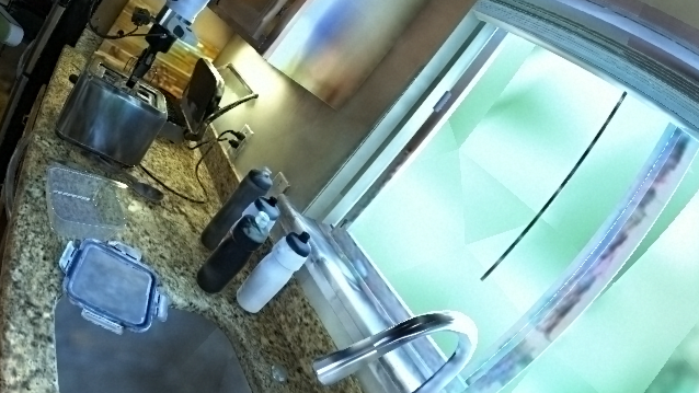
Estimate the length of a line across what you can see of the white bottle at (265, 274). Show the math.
Physical size ≈ 7.4 cm
Edge pixels: (256, 266), (281, 288)
Size in the image = √((281 - 256)² + (288 - 266)²) = 33 px
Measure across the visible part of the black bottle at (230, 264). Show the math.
Physical size ≈ 7.2 cm
Edge pixels: (214, 250), (239, 272)
Size in the image = √((239 - 214)² + (272 - 250)²) = 33 px
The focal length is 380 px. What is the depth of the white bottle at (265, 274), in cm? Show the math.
Distance from the camera = focal length × physical size / size in the image = 380 × 7.4 / 33 = 85.2 cm
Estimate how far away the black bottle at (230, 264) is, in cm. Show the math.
Distance from the camera = focal length × physical size / size in the image = 380 × 7.2 / 33 = 82.9 cm
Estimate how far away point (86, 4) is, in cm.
135.5
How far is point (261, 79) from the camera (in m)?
1.386
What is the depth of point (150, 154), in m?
1.159
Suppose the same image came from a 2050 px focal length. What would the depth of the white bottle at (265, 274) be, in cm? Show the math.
Distance from the camera = focal length × physical size / size in the image = 2050 × 7.4 / 33 = 459.7 cm
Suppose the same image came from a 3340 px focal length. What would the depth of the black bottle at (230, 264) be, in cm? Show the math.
Distance from the camera = focal length × physical size / size in the image = 3340 × 7.2 / 33 = 728.7 cm
